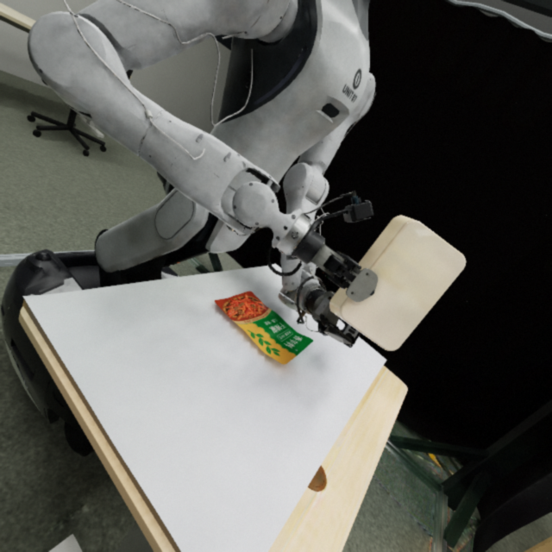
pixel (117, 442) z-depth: 39.4 cm
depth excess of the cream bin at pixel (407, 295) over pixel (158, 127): 8.8 cm
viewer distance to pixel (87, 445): 88.7 cm
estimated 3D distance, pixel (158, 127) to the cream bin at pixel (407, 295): 47.8 cm
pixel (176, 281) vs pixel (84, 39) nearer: pixel (84, 39)
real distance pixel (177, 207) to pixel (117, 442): 57.3 cm
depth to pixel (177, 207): 81.0 cm
